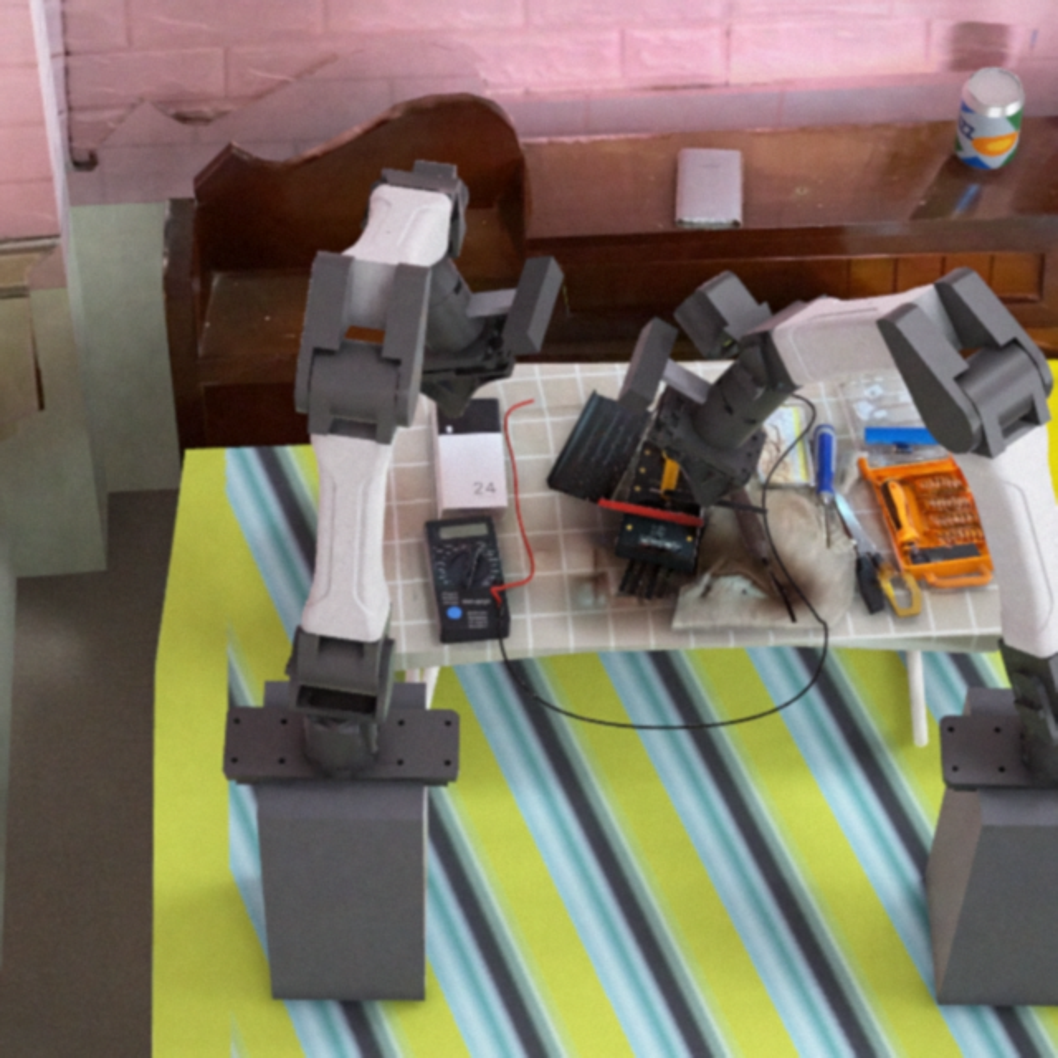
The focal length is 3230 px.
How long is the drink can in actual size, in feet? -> 0.3 ft.
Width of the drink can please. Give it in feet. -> 0.2 ft.
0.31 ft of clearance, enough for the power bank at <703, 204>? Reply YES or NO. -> YES.
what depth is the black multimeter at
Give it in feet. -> 9.7 ft.
